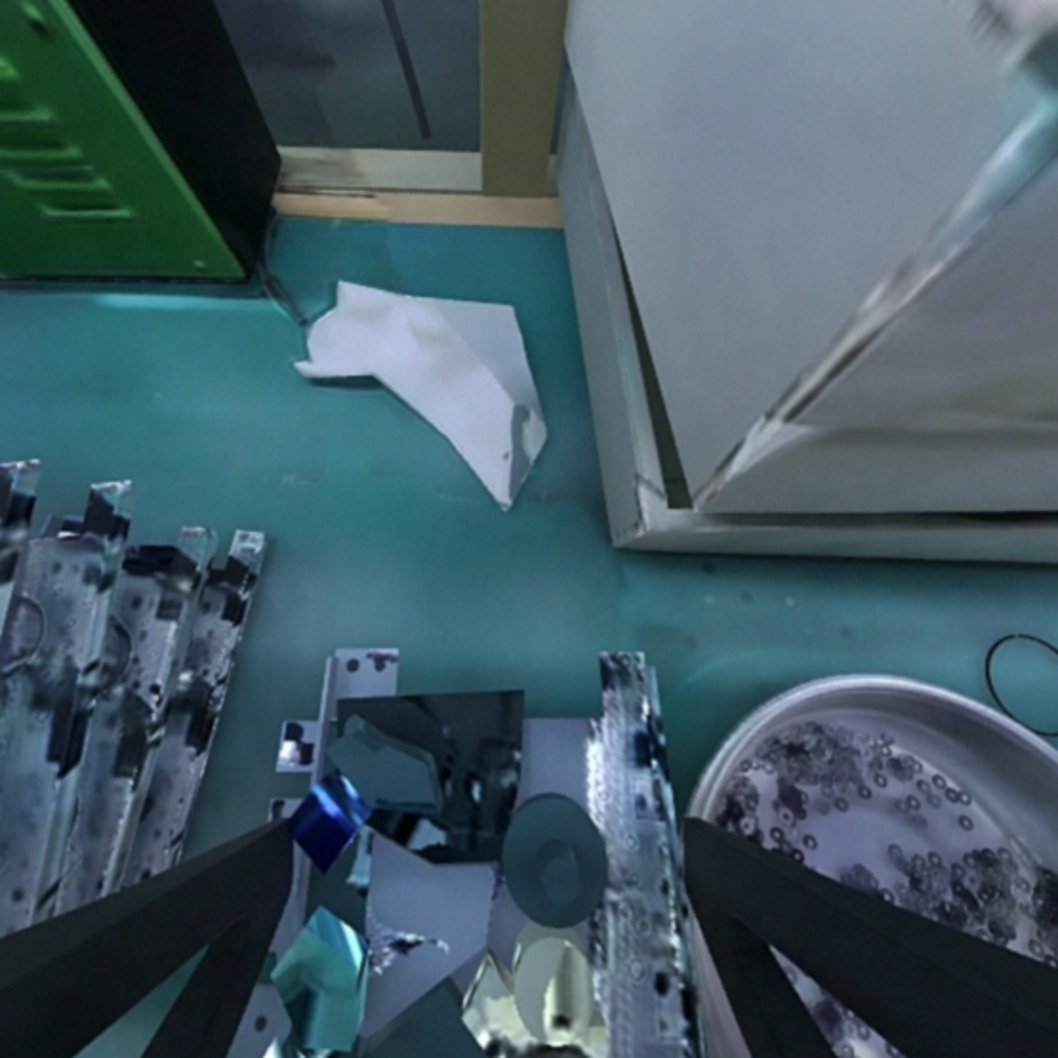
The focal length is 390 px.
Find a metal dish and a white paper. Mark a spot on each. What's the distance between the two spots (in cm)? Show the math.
Metal dish: pixel (940, 731), depth ≈ 12.1 cm
White paper: pixel (452, 342), depth ≈ 17.4 cm
Difference across the image ≈ 21.0 cm
Depth difference = 17.4 - 12.1 = 5.3 cm
Distance = sqrt(difference across the image^2 + depth difference^2) = sqrt(21.0^2 + 5.3^2) = 21.7 cm
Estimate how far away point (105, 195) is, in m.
0.153
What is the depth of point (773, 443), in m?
0.068
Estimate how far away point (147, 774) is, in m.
0.105
